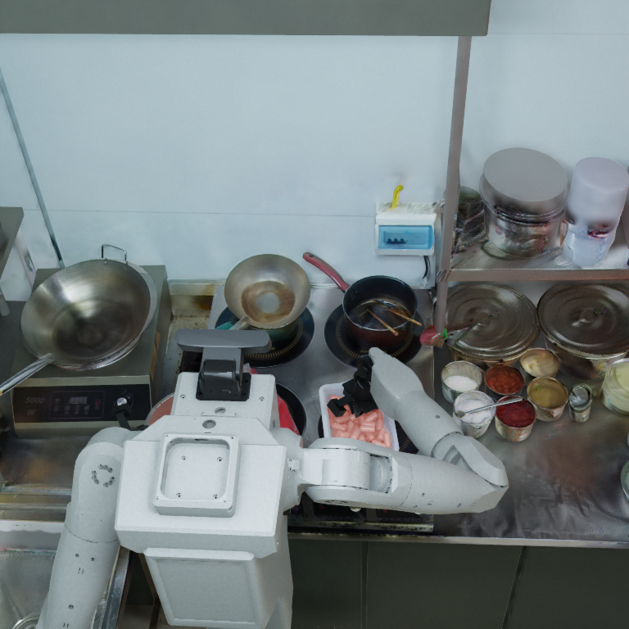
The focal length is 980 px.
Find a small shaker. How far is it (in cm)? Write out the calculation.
Location: (577, 400)
Opposite edges: (580, 383), (580, 421)
Apparent size = 421 - 383 = 38 px
True size ≈ 11.3 cm
Distance = focal length · true size / apparent size = 980 · 11.3 / 38 = 291.4 cm
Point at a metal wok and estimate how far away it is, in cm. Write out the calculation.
Location: (286, 292)
Opposite edges: (224, 293), (310, 288)
Apparent size = √((310 - 224)² + (293 - 288)²) = 86 px
True size ≈ 24.4 cm
Distance = focal length · true size / apparent size = 980 · 24.4 / 86 = 278.0 cm
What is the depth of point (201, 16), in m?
1.801
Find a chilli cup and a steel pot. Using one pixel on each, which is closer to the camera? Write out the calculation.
Chilli cup: at (503, 386), depth ≈ 283.1 cm
Steel pot: at (513, 189), depth ≈ 243.6 cm
Compare the depths: 243.6 < 283.1
Closer to the camera: steel pot
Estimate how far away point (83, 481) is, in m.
1.817
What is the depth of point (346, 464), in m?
1.782
